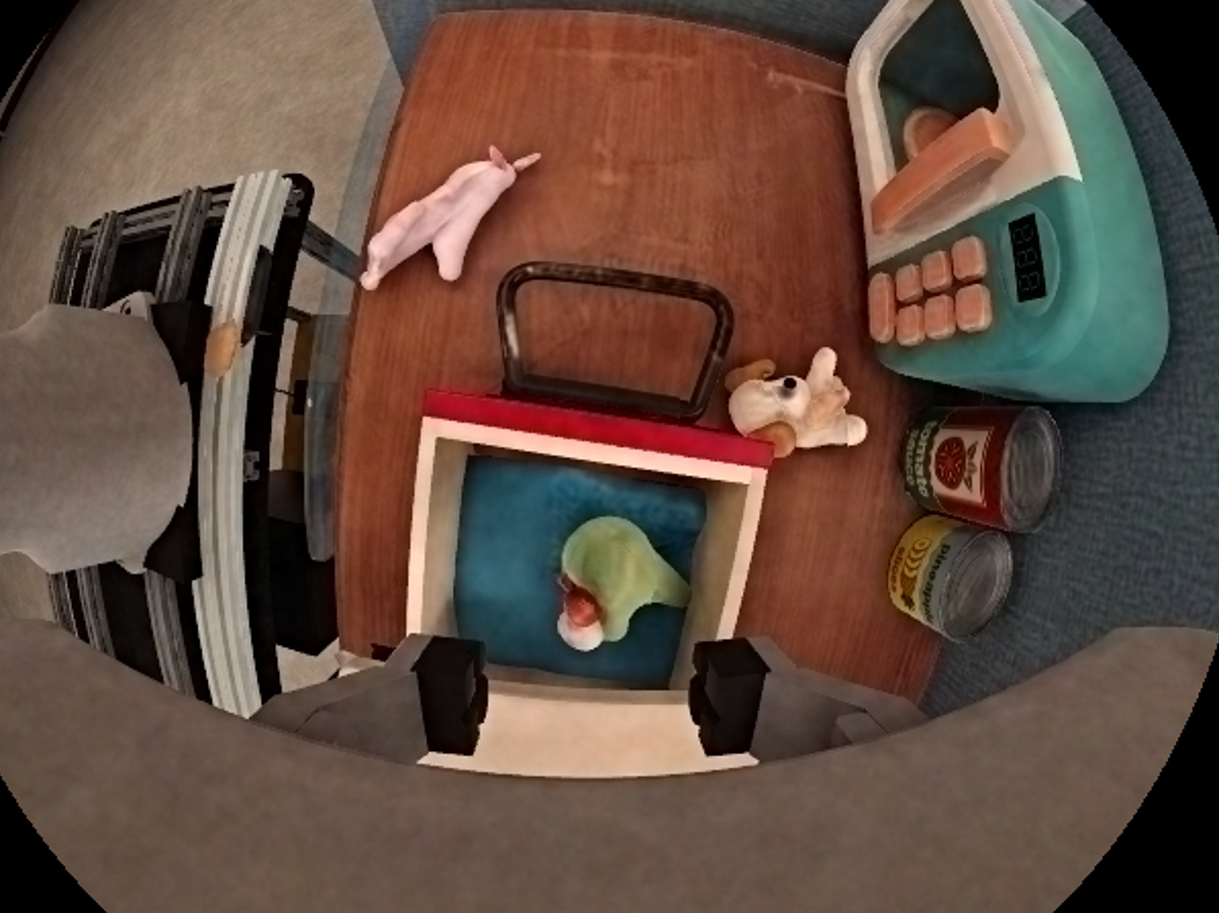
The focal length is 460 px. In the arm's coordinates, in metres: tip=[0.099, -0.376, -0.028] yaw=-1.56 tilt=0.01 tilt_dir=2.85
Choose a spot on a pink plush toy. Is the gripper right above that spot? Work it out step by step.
Pink plush toy: at (423, 219)
Spot straight below the gripper: (586, 579)
Offset right in the image ~ -0.081 m
Offset up in the image ~ 0.149 m
Image right, in the arm's axes = (cos(yaw), sin(yaw)) = (cos(-1.56), sin(-1.56)) = (0.011, -1.000)
Image up, in the arm's axes = (-sin(yaw), cos(yaw)) = (1.000, 0.011)
Move = offset right * image right + offset up * image up = -0.081 * (0.011, -1.000) + 0.149 * (1.000, 0.011) = (0.148, 0.083) m
New position = tip + move = (0.099, -0.376) + (0.148, 0.083) = (0.247, -0.293) m
Distance to move = sqrt(0.148**2 + 0.083**2) = 0.170 m
Lined up (within 0.02 m)? 0.170 >= 0.02, so no
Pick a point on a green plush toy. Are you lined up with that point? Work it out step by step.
Green plush toy: at (603, 603)
Spot straight below the gripper: (586, 579)
Offset right in the image ~ 0.005 m
Offset up in the image ~ -0.006 m
Image right, in the arm's axes = (cos(yaw), sin(yaw)) = (cos(-1.56), sin(-1.56)) = (0.011, -1.000)
Image up, in the arm's axes = (-sin(yaw), cos(yaw)) = (1.000, 0.011)
Move = offset right * image right + offset up * image up = 0.005 * (0.011, -1.000) + (-0.006) * (1.000, 0.011) = (-0.006, -0.005) m
New position = tip + move = (0.099, -0.376) + (-0.006, -0.005) = (0.093, -0.381) m
Distance to move = sqrt((-0.006)**2 + (-0.005)**2) = 0.008 m
Lined up (within 0.02 m)? 0.008 < 0.02, so yes
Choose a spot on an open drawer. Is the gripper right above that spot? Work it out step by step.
Open drawer: at (523, 425)
Spot straight below the gripper: (586, 579)
Offset right in the image ~ -0.019 m
Offset up in the image ~ 0.048 m
Image right, in the arm's axes = (cos(yaw), sin(yaw)) = (cos(-1.56), sin(-1.56)) = (0.011, -1.000)
Image up, in the arm's axes = (-sin(yaw), cos(yaw)) = (1.000, 0.011)
Move = offset right * image right + offset up * image up = -0.019 * (0.011, -1.000) + 0.048 * (1.000, 0.011) = (0.048, 0.020) m
New position = tip + move = (0.099, -0.376) + (0.048, 0.020) = (0.147, -0.356) m
Distance to move = sqrt(0.048**2 + 0.020**2) = 0.052 m
Lined up (within 0.02 m)? 0.052 >= 0.02, so no
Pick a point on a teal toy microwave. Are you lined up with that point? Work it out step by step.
Teal toy microwave: at (977, 242)
Spot straight below the gripper: (586, 579)
Offset right in the image ~ 0.151 m
Offset up in the image ~ 0.123 m
Image right, in the arm's axes = (cos(yaw), sin(yaw)) = (cos(-1.56), sin(-1.56)) = (0.011, -1.000)
Image up, in the arm's axes = (-sin(yaw), cos(yaw)) = (1.000, 0.011)
Move = offset right * image right + offset up * image up = 0.151 * (0.011, -1.000) + 0.123 * (1.000, 0.011) = (0.125, -0.150) m
New position = tip + move = (0.099, -0.376) + (0.125, -0.150) = (0.224, -0.526) m
Distance to move = sqrt(0.125**2 + (-0.150)**2) = 0.195 m
Lined up (within 0.02 m)? 0.195 >= 0.02, so no
